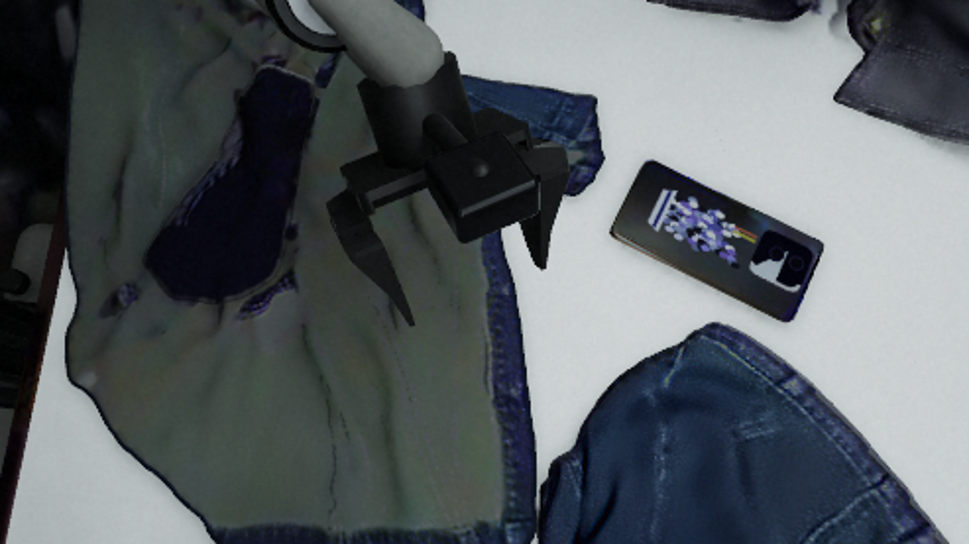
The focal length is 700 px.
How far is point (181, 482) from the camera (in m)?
0.53
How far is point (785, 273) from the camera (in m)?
0.57
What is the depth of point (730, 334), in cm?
56.0
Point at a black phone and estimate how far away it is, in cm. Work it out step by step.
Position in the image: (765, 273)
Edges: (627, 195), (809, 286)
Span in the image = √((809 - 627)² + (286 - 195)²) = 203 px
Real span ≈ 16.3 cm
Depth = focal length × real span / span in the image = 700 × 16.3 / 203 = 56.2 cm
